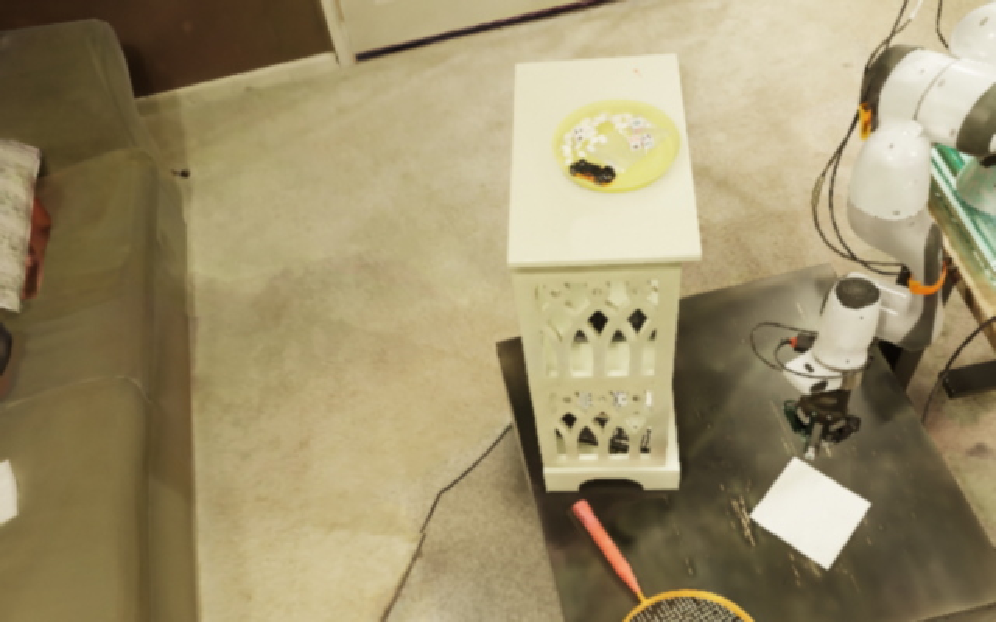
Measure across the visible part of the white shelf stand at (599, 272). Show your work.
True span ≈ 23.5 cm
Edge pixels: (512, 274), (681, 271)
Apparent span = √((681 - 512)² + (274 - 271)²) = 169 px
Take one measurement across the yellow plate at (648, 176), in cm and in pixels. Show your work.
True span ≈ 18.7 cm
Edge pixels: (550, 145), (680, 145)
Apparent span = 680 - 550 = 130 px
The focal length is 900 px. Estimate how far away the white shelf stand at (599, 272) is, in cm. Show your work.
Distance = focal length × true span / apparent span = 900 × 23.5 / 169 = 125.1 cm
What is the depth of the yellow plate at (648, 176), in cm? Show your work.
Distance = focal length × true span / apparent span = 900 × 18.7 / 130 = 129.5 cm
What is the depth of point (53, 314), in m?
2.231
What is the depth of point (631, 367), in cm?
144.5
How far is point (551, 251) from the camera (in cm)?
121.9
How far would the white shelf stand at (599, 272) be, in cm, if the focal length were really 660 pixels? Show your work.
Distance = focal length × true span / apparent span = 660 × 23.5 / 169 = 91.8 cm
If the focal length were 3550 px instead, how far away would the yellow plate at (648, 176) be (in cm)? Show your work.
Distance = focal length × true span / apparent span = 3550 × 18.7 / 130 = 510.7 cm
